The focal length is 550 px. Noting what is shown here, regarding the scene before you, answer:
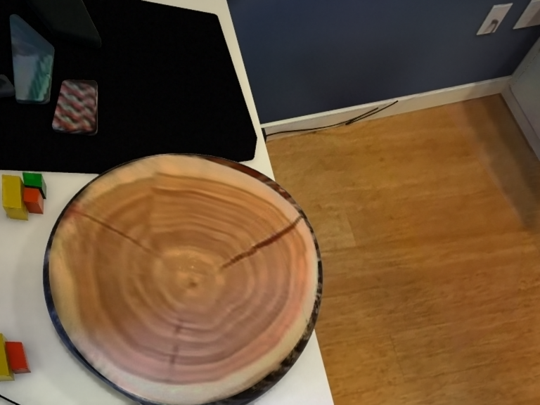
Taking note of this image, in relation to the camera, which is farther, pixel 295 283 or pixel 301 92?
pixel 301 92

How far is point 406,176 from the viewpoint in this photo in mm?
1842

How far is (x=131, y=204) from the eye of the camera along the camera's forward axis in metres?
0.746

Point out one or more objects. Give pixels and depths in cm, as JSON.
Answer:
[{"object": "flat angular slab", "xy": [41, 57], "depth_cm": 92.5}, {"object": "block", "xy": [13, 353], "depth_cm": 68.0}, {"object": "striped rectangular container", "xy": [68, 114], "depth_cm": 87.1}, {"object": "wood slice", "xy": [156, 233], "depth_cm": 72.8}]

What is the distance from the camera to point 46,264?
27.37 inches

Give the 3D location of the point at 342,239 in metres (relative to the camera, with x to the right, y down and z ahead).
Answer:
(0.224, 0.114, 1.688)

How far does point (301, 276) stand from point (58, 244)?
1.050ft

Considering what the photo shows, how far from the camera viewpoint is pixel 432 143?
1929 mm

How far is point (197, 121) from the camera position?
919 mm

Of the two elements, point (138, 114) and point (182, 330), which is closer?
point (182, 330)

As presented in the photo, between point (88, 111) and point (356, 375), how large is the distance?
101.0cm

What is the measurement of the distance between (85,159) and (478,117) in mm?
1597

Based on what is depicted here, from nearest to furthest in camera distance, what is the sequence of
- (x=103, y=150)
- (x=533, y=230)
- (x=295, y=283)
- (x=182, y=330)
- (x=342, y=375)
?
(x=182, y=330) < (x=295, y=283) < (x=103, y=150) < (x=342, y=375) < (x=533, y=230)

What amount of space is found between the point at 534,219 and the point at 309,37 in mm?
985

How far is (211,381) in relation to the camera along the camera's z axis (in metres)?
0.656

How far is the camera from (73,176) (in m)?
0.837

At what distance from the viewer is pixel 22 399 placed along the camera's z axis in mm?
674

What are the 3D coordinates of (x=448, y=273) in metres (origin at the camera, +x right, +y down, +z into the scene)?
(0.549, 0.219, 1.680)
